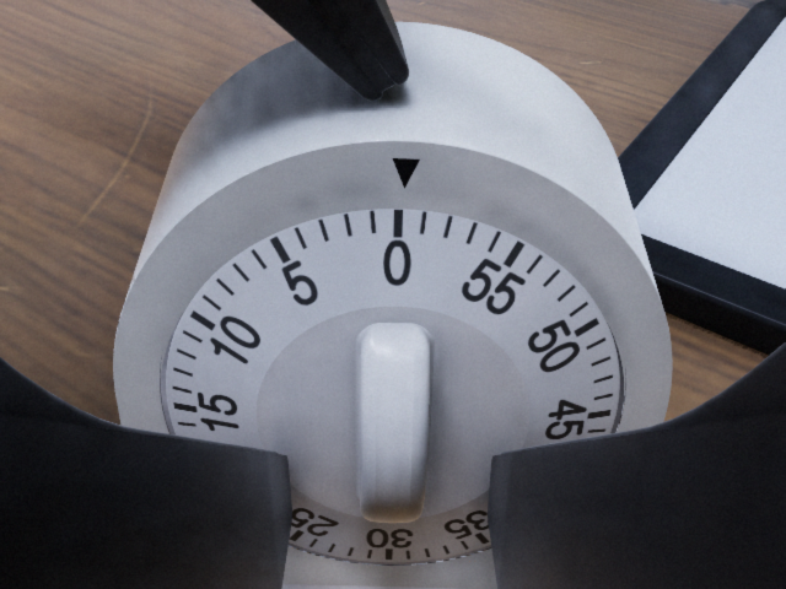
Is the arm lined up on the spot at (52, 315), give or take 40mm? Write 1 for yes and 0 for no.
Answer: 0
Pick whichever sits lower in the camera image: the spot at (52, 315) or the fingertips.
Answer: the fingertips
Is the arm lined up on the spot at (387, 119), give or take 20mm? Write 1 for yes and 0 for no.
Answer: 0
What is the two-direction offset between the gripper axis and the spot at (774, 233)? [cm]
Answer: 10.2 to the right / 1.0 down
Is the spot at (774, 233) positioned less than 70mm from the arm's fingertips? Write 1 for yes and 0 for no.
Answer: 0
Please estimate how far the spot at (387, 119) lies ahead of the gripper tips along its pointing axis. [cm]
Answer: 0.6
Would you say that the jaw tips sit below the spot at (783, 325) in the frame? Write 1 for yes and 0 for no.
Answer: 1
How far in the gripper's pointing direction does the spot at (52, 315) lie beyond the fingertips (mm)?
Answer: 78
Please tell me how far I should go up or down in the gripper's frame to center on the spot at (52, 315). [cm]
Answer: 1.9 down
